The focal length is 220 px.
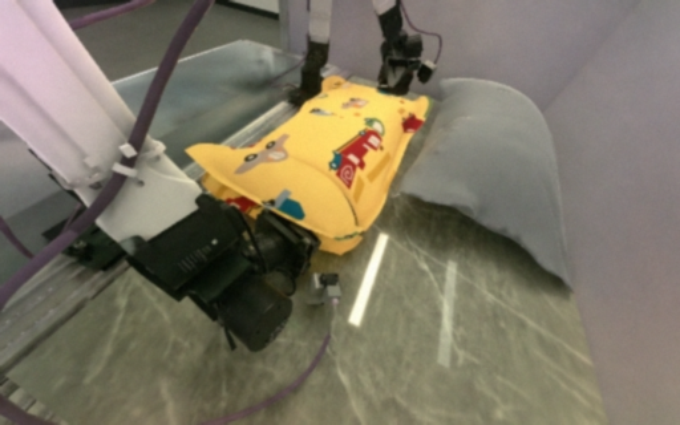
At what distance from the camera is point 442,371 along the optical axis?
12.04 inches

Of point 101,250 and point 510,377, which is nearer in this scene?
point 510,377

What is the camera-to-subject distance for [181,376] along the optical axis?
0.27 metres

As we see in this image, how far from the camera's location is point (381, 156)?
0.44 meters

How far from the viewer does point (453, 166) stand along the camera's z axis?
1.368 ft

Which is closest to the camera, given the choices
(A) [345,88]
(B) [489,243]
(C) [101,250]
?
(C) [101,250]

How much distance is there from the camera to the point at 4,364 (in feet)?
0.85

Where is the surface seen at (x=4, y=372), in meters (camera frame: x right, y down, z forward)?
(-0.408, 0.195, 0.268)

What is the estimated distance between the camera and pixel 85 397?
250 mm

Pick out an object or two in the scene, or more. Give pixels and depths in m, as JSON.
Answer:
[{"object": "gray cloth", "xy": [497, 153], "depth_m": 0.413}, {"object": "yellow pillow", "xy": [338, 149], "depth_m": 0.413}]

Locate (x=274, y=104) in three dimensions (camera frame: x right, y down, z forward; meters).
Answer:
(-0.206, -0.339, 0.691)

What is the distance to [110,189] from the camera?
0.412 feet

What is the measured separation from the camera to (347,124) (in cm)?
47.2

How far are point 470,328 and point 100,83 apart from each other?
47.6 centimetres

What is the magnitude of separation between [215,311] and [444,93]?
785 mm

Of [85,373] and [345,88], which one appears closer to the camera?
[85,373]

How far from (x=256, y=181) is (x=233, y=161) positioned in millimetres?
61

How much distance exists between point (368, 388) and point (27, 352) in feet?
1.44
